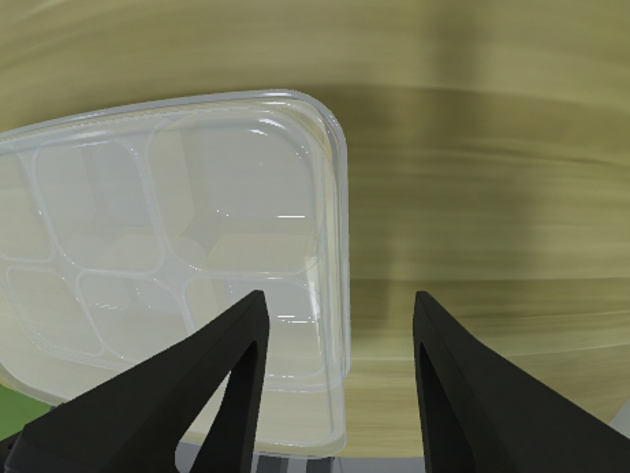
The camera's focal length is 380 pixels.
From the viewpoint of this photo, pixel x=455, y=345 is 6.7 cm away.
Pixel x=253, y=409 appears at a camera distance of 9.3 cm.
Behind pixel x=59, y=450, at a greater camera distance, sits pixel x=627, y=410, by 30.5 cm.
